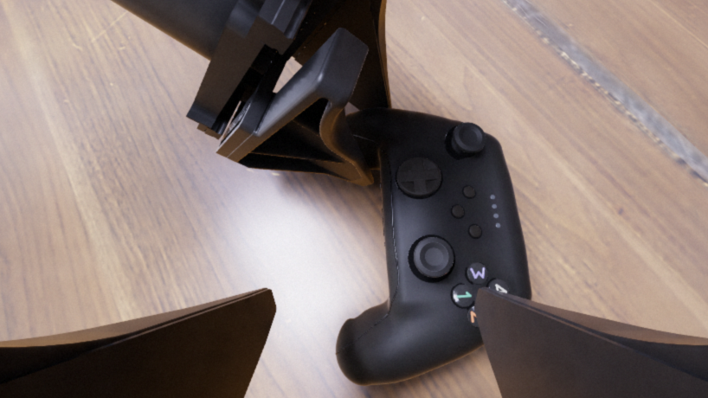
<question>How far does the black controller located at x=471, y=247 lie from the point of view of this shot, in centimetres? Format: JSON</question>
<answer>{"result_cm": 15.1}</answer>
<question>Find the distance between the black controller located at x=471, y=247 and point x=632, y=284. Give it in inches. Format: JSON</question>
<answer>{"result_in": 4.7}</answer>
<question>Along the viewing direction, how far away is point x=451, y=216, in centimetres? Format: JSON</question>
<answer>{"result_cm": 15.4}</answer>
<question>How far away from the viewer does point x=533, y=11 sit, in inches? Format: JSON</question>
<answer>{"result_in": 9.9}</answer>
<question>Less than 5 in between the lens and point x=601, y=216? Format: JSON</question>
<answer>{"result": false}</answer>
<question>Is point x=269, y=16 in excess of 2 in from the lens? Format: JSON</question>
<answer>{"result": true}</answer>
